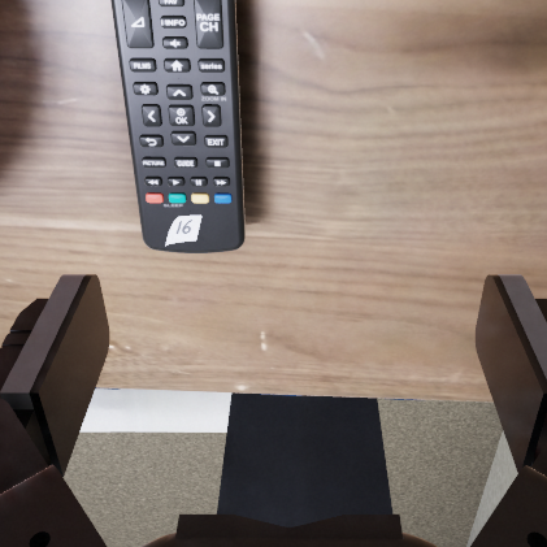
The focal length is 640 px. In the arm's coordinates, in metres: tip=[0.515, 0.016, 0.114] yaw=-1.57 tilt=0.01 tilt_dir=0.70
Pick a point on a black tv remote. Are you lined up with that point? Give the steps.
Black tv remote: pixel (196, 152)
Going straight down, the gripper lands at: (295, 92)
Error right in the picture ≈ -0.039 m
Error up in the picture ≈ -0.018 m
Picture right, in the arm's axes = (cos(yaw), sin(yaw)) = (cos(-1.57), sin(-1.57)) = (0.001, -1.000)
Picture up, in the arm's axes = (-sin(yaw), cos(yaw)) = (1.000, 0.001)
Move = error right × picture right + error up × picture up = -0.039 × (0.001, -1.000) + (-0.018) × (1.000, 0.001) = (-0.018, 0.039) m
Target = tip + move = (0.515, 0.016) + (-0.018, 0.039) = (0.497, 0.055) m
Distance to move = √((-0.018)² + 0.039²) = 0.043 m
Lined up (within 0.02 m)? 0.043 ≥ 0.02, so no
